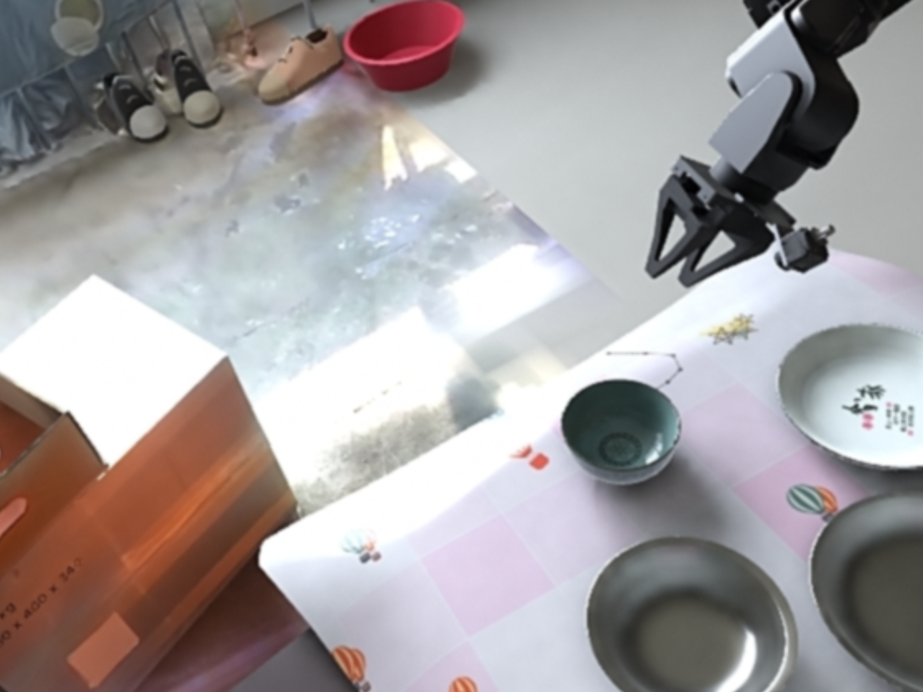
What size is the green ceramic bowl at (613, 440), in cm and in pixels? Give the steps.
Actual span ≈ 11.0 cm
Edge pixels: (562, 431), (680, 431)
Span in the image = 680 - 562 = 118 px
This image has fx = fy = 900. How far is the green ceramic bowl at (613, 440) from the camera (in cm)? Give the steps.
Depth = focal length · actual span / span in the image = 900 · 11.0 / 118 = 83.9 cm
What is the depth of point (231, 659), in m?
1.37
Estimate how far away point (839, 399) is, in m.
0.89
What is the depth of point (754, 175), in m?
0.73
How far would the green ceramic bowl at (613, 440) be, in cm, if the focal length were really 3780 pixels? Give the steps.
Depth = focal length · actual span / span in the image = 3780 · 11.0 / 118 = 352.4 cm
